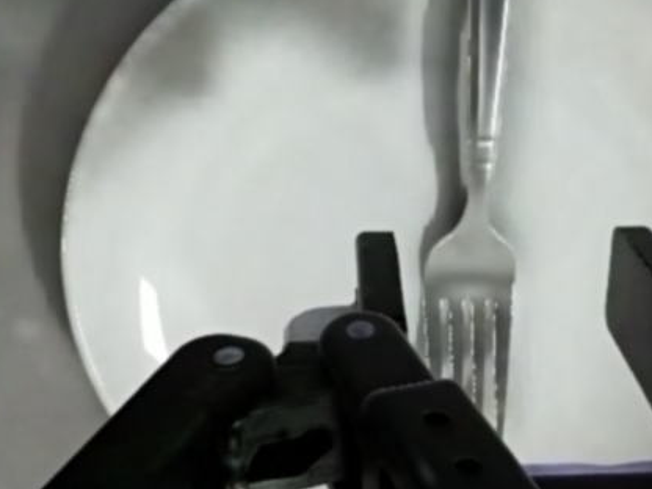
Operator: Report the depth value at the spot at (140,339).
Robot: 249mm.
Operator: distance camera the spot at (289,90)
Robot: 227mm.
Operator: Looking at this photo, what's the depth of the spot at (315,317)?
Robot: 143mm.
Operator: Let me check the distance from the spot at (289,90) to the spot at (85,334).
Robot: 84mm.
Operator: The spot at (467,417) or the spot at (85,334): which one is nearer the camera?
Robot: The spot at (467,417).
Operator: From this vantage point, how far off is the spot at (464,251)?
Robot: 241mm.
Operator: Along the viewing direction, how far away is the spot at (90,132)?
Robot: 216mm.
